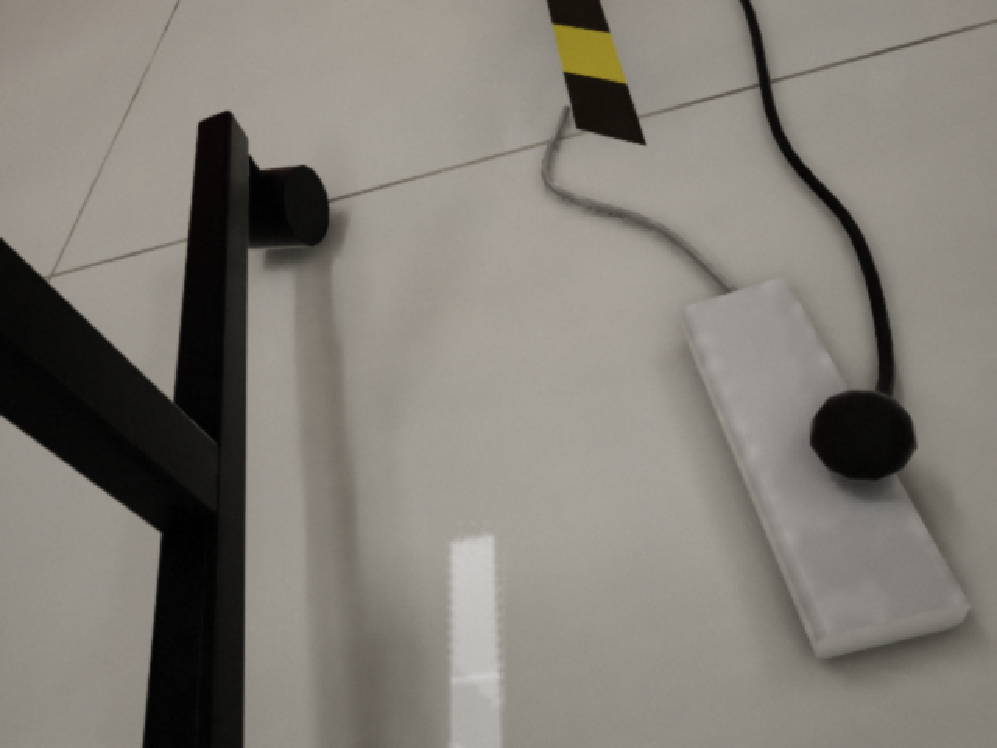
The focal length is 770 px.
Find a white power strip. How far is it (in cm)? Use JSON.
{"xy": [841, 560], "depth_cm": 29.6}
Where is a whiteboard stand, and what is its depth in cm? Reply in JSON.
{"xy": [58, 387], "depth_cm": 24.2}
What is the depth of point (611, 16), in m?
0.630
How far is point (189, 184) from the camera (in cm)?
66.1
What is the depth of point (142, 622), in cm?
40.3
